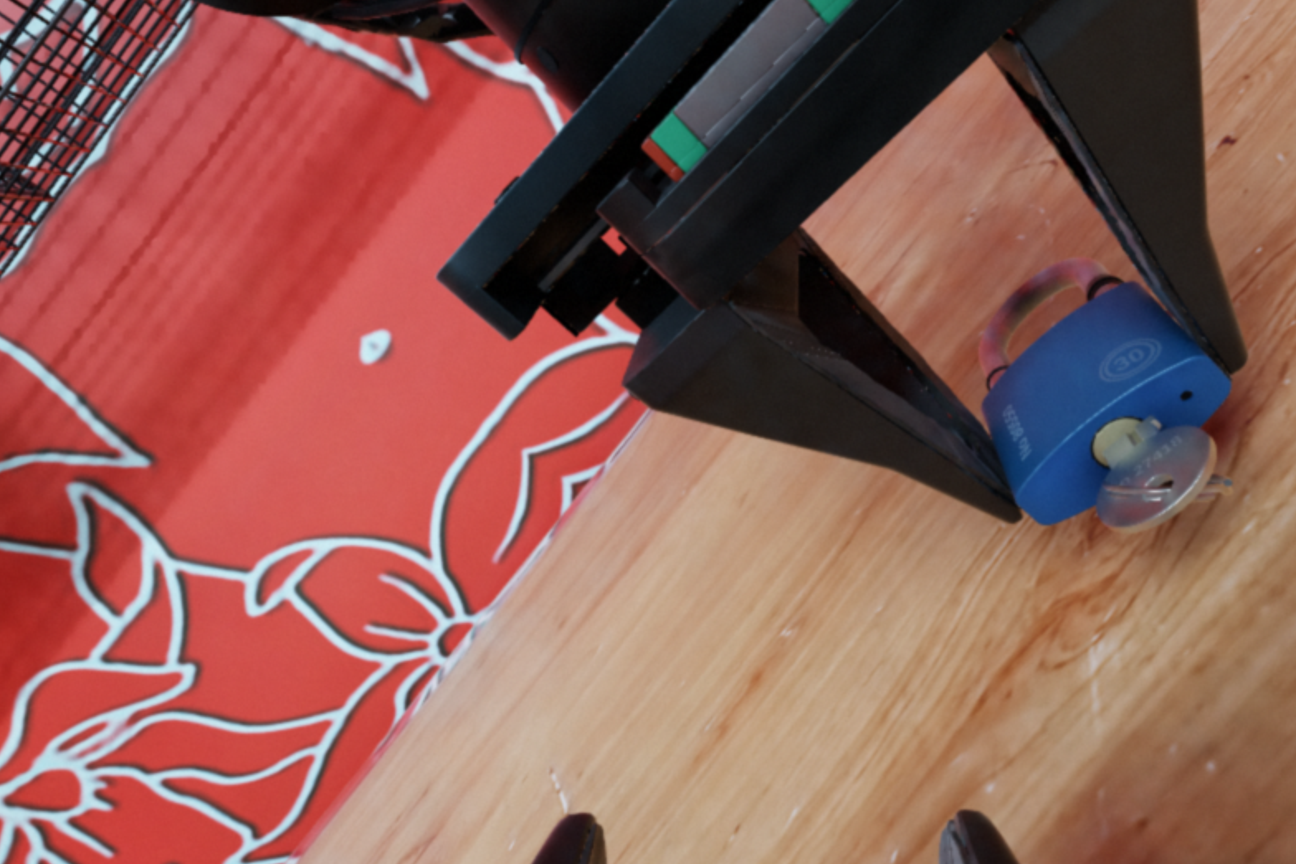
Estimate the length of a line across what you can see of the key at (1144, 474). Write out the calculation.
Physical size: about 1.9 cm
Endpoints: (1097, 495), (1214, 445)
Apparent size = sqrt((1214 - 1097)^2 + (495 - 445)^2) = 127 px
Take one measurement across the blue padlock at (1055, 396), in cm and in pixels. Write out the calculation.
Physical size: about 3.6 cm
Endpoints: (993, 442), (1168, 313)
Apparent size = sqrt((1168 - 993)^2 + (442 - 313)^2) = 217 px
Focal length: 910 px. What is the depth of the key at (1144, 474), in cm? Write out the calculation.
Depth = focal length * physical size / apparent size = 910 * 1.9 / 127 = 13.6 cm
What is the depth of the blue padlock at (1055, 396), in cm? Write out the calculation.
Depth = focal length * physical size / apparent size = 910 * 3.6 / 217 = 15.1 cm
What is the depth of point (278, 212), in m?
0.45
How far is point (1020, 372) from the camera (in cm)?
17.2
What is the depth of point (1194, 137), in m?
0.11
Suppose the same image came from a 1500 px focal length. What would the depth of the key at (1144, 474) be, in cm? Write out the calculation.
Depth = focal length * physical size / apparent size = 1500 * 1.9 / 127 = 22.4 cm
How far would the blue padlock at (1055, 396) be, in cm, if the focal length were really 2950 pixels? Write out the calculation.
Depth = focal length * physical size / apparent size = 2950 * 3.6 / 217 = 48.9 cm
